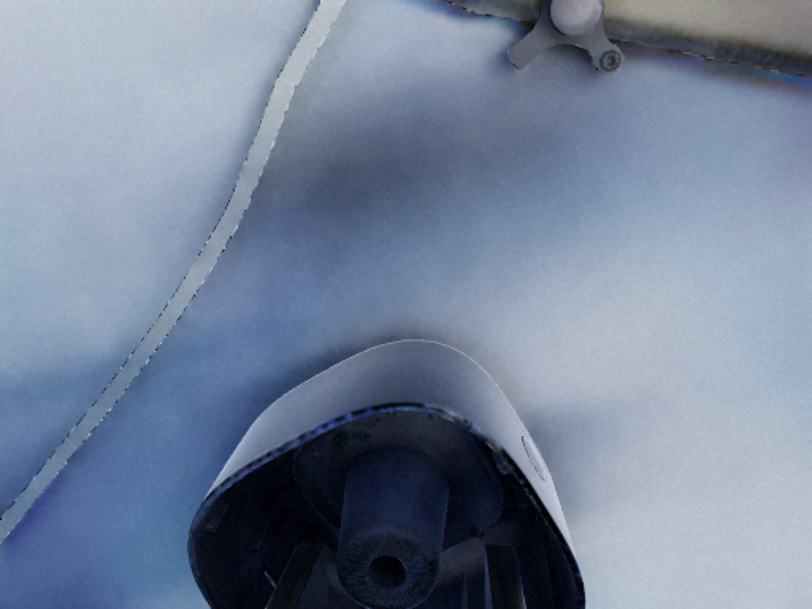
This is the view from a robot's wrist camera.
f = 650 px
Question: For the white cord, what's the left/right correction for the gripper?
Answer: 3.8 cm to the left.

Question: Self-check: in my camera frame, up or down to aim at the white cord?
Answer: Up.

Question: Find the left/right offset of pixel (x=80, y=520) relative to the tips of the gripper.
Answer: 10.4 cm to the left.

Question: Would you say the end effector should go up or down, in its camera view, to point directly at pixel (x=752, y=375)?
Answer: Up.

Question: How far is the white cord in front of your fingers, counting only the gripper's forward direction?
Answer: 0.6 cm.

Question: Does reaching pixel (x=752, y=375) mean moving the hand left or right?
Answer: Right.

